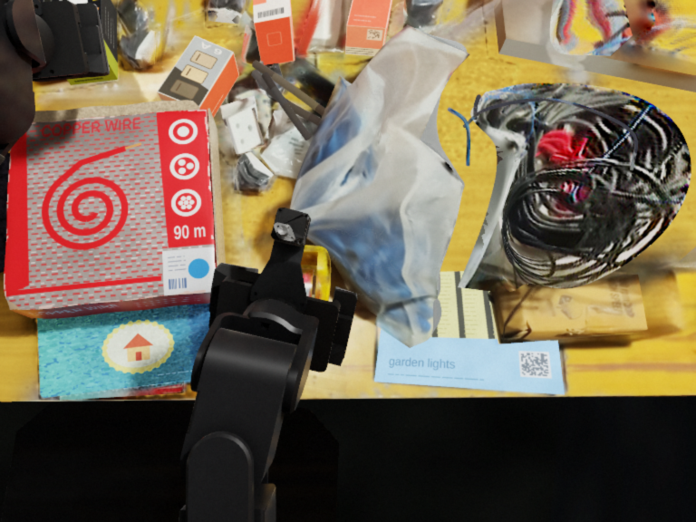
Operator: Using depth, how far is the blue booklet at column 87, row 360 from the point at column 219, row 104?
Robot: approx 34.4 cm
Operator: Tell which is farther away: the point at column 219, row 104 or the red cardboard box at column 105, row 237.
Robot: It's the point at column 219, row 104.
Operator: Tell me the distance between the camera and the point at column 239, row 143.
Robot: I'd say 71.8 cm.
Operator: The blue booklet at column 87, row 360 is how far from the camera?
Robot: Estimated at 66.6 cm.
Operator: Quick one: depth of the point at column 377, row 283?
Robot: Close to 65.0 cm.
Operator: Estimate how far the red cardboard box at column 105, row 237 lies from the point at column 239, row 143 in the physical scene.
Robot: Estimated: 18.9 cm.
